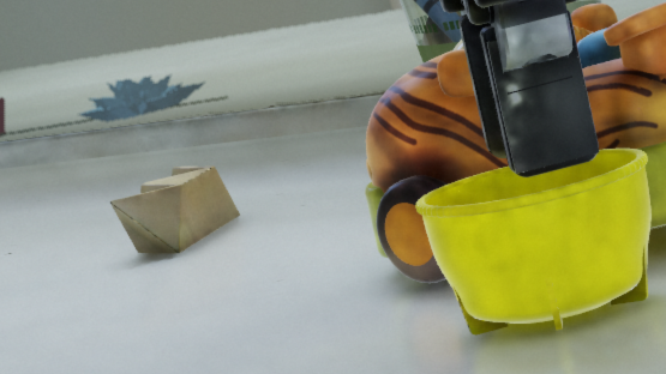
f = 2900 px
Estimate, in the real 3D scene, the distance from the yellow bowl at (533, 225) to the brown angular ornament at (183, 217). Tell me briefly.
30.3 cm
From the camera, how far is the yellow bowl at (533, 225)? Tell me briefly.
70.1 cm or so.
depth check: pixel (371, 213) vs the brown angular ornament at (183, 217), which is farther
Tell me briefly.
It's the brown angular ornament at (183, 217).
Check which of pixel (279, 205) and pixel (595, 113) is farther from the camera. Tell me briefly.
Pixel (279, 205), I'd say.
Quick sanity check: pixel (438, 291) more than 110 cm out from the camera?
no
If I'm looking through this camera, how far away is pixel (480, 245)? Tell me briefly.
About 70.7 cm.
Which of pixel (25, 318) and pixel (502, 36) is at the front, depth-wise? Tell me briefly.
Pixel (502, 36).
